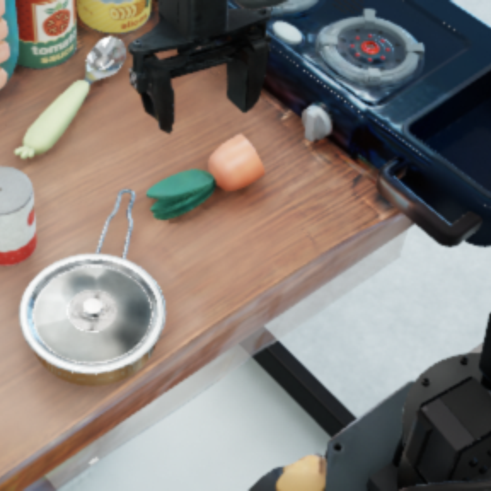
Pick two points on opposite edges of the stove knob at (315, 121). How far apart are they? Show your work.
Real size ≈ 2.9 cm
Edge pixels: (312, 105), (320, 139)
Size in the image = √((320 − 312)² + (139 − 105)²) = 35 px
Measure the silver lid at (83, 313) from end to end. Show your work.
Real size ≈ 9.8 cm
Edge pixels: (19, 313), (165, 313)
Size in the image = 165 − 19 = 146 px
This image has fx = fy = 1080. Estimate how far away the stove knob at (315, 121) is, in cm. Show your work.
Depth = focal length × real size / size in the image = 1080 × 2.9 / 35 = 89.5 cm
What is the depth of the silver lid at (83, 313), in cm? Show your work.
Depth = focal length × real size / size in the image = 1080 × 9.8 / 146 = 72.5 cm
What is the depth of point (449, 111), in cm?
88.6
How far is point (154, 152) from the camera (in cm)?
87.3
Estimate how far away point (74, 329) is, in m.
0.724
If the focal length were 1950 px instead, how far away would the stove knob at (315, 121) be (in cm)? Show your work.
Depth = focal length × real size / size in the image = 1950 × 2.9 / 35 = 161.6 cm
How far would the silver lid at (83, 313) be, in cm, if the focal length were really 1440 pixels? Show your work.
Depth = focal length × real size / size in the image = 1440 × 9.8 / 146 = 96.7 cm
